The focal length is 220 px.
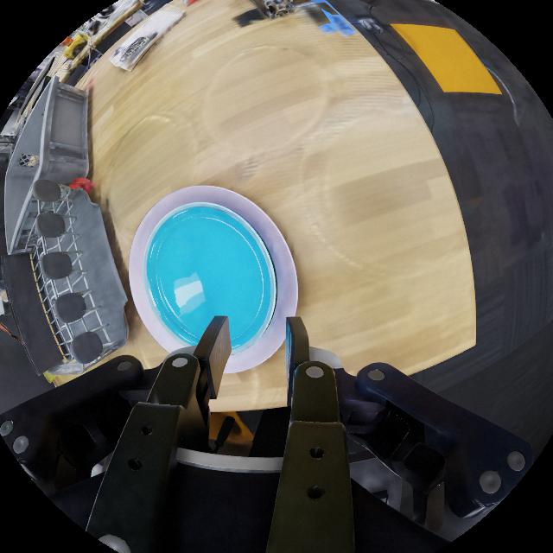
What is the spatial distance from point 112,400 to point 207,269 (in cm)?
20.4

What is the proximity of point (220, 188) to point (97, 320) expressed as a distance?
343mm

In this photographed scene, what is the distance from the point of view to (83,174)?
0.888 ft

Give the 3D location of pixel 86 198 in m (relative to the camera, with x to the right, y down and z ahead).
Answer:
(-0.323, -0.133, 0.258)

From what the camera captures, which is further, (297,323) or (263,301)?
(263,301)

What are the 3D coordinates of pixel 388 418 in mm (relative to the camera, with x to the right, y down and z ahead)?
(34, 44, 51)

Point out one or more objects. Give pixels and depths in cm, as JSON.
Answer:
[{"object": "dish rack", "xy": [90, 320], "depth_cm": 31.5}, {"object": "grey plastic bin", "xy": [68, 165], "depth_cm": 23.2}, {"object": "bright blue plate", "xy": [193, 281], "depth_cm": 25.6}]

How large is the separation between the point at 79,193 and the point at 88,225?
75mm

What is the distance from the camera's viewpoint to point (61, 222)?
20.7 cm

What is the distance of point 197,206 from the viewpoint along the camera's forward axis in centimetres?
22.3

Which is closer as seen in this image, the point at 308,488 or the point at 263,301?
the point at 308,488

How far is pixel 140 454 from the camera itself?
24 mm

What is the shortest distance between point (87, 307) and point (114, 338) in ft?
0.293

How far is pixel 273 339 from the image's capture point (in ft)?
0.831

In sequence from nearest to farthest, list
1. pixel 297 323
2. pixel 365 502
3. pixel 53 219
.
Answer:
1. pixel 365 502
2. pixel 297 323
3. pixel 53 219

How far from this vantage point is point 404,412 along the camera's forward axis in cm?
4.0

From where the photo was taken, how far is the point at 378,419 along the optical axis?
54mm

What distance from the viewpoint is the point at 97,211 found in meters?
0.268
